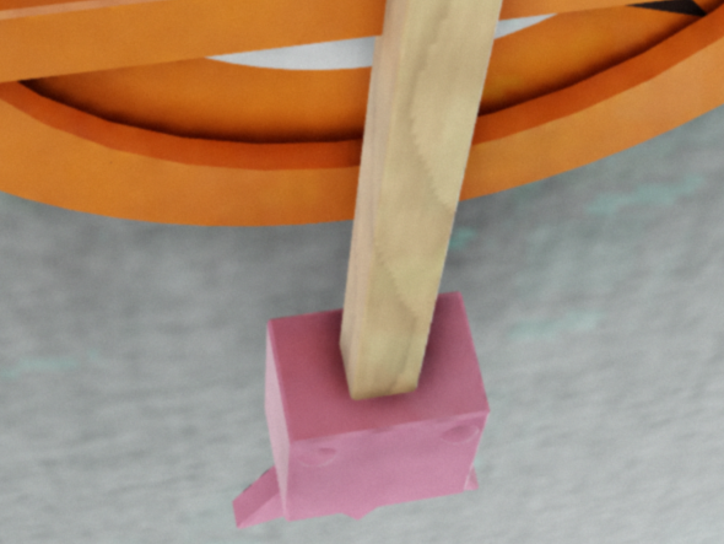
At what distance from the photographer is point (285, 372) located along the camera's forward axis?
12.9cm

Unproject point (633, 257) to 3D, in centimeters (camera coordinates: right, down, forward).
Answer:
(2.5, -0.1, 15.8)

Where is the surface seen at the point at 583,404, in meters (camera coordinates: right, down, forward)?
(0.024, 0.014, 0.191)

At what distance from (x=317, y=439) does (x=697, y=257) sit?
5.0 cm

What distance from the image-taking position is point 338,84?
4.37 inches

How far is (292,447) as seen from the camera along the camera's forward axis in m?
0.13

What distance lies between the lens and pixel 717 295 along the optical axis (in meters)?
0.17

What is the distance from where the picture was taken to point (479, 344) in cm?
16.9

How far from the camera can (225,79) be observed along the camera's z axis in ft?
0.35

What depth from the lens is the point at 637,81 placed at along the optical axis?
112mm

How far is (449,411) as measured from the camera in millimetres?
129

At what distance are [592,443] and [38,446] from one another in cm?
6.7

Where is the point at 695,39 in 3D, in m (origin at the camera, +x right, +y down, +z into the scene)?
(0.021, -0.015, 0.110)

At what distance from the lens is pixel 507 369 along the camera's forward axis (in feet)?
0.58
